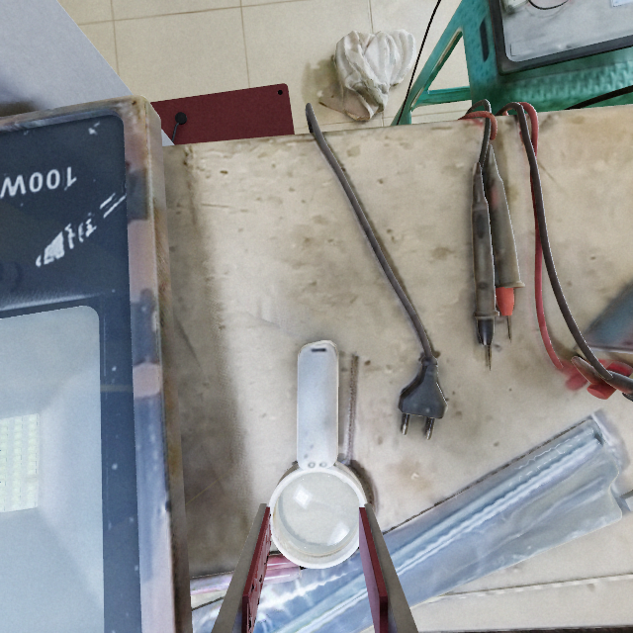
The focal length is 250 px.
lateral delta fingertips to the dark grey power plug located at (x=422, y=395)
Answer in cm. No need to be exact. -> Roughly 8 cm to the right.
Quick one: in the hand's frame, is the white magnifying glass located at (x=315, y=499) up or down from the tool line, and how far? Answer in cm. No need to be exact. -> It's 2 cm down in the gripper's frame.
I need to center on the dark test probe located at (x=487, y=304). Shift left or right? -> Right.
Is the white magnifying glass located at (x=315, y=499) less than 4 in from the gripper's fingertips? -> yes
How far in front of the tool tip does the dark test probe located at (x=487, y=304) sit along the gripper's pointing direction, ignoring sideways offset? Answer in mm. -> 53 mm forward.
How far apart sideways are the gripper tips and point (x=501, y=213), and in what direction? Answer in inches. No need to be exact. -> Estimate: 5 in to the right.
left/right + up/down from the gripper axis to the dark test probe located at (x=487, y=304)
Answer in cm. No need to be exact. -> You'd move 13 cm to the right and 12 cm up.
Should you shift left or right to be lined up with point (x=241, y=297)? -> For point (x=241, y=297), it's left.
